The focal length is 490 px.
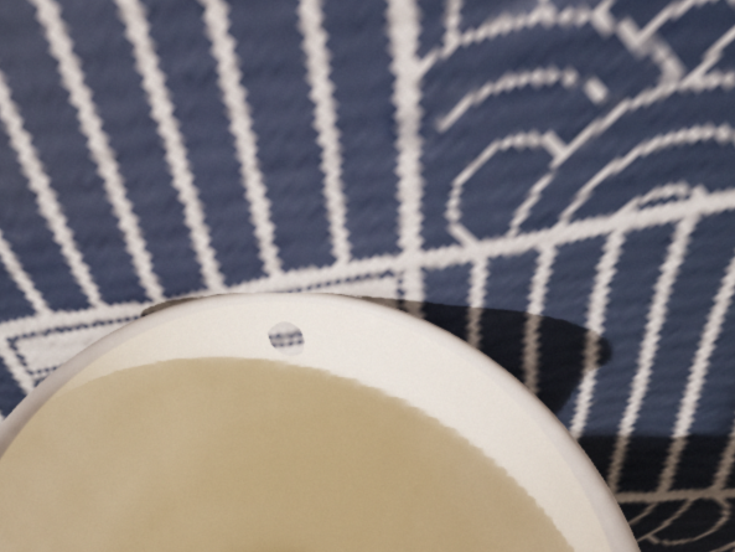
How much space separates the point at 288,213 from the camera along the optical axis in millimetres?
78

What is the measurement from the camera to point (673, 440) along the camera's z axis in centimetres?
12.1

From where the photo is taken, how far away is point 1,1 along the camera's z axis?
55 mm

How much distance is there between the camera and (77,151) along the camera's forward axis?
0.07 meters

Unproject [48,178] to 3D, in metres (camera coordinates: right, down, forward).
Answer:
(-0.048, -0.015, 0.067)

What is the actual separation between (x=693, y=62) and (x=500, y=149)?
0.03m

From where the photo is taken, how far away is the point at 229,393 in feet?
0.30

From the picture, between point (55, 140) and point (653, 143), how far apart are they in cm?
8.8

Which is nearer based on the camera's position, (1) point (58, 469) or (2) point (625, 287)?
(1) point (58, 469)

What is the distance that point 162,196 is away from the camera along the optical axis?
72 millimetres

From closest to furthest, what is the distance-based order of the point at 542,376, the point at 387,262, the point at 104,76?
the point at 104,76 < the point at 387,262 < the point at 542,376

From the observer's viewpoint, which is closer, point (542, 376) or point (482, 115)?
point (482, 115)

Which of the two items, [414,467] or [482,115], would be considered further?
[414,467]

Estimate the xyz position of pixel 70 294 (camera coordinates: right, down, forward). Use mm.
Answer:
(-52, 3, 77)

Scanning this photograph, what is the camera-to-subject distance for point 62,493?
66mm

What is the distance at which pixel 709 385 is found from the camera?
11.4 centimetres

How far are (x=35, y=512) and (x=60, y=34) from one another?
65 millimetres

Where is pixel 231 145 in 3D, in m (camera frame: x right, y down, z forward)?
(-0.021, -0.019, 0.071)

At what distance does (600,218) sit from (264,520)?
0.10m

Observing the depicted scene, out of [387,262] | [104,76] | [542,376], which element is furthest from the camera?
[542,376]

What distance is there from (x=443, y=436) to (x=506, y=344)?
2.3 cm

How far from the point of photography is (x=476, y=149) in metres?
0.08
